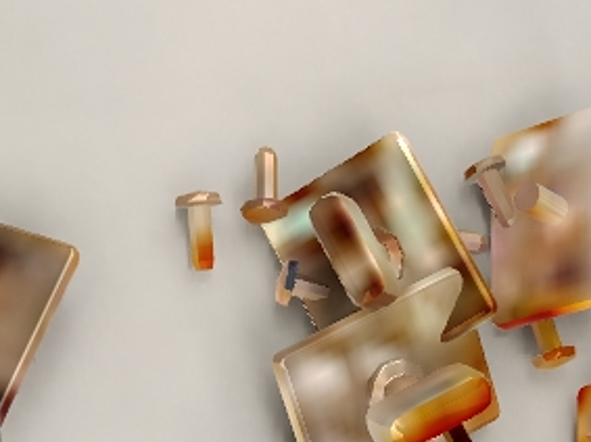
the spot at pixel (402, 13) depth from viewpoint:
294 millimeters
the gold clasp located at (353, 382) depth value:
264 millimeters
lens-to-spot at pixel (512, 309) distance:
277 millimeters
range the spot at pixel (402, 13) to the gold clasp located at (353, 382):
54 millimeters
